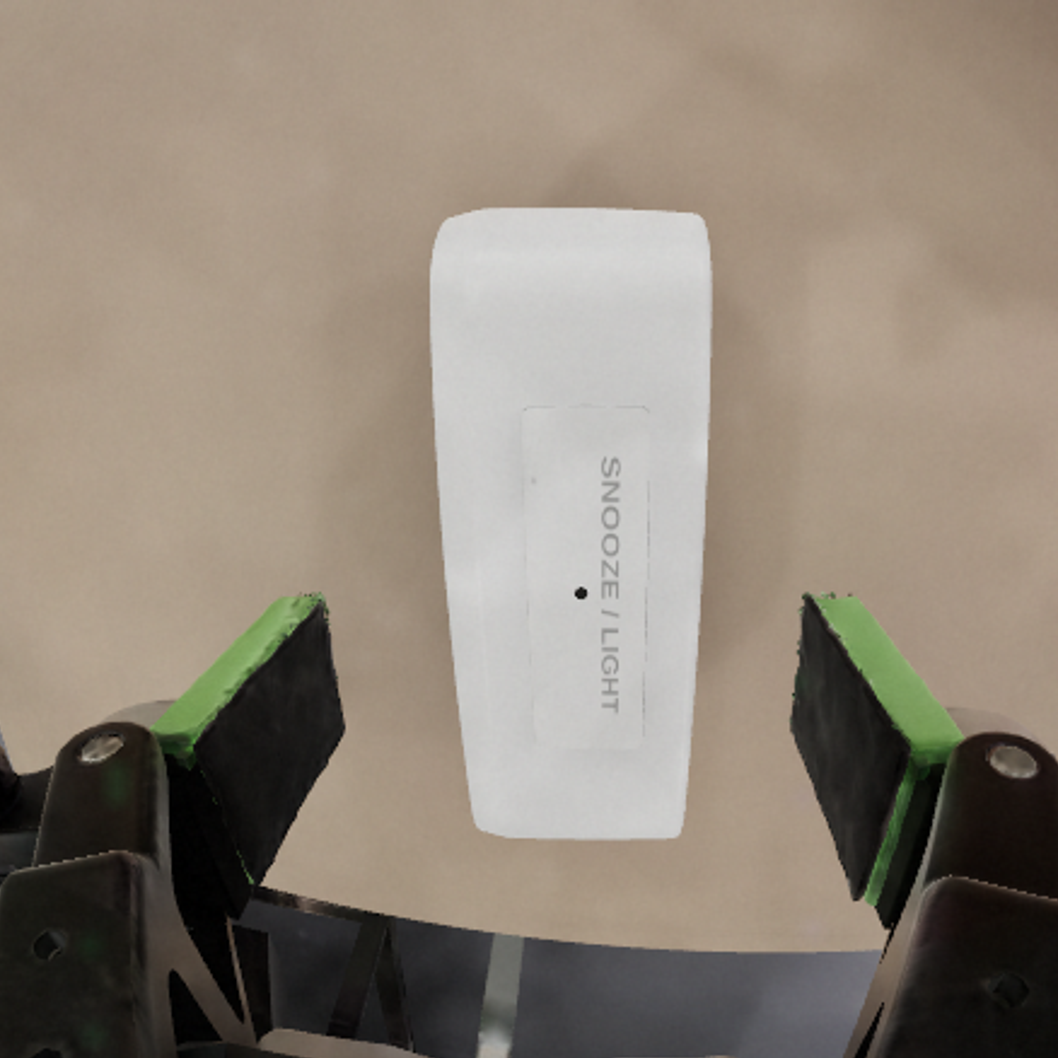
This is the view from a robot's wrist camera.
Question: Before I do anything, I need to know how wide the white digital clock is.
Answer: The white digital clock: about 4.6 centimeters.

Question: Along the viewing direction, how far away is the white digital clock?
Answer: Depth: 10.7 centimeters.

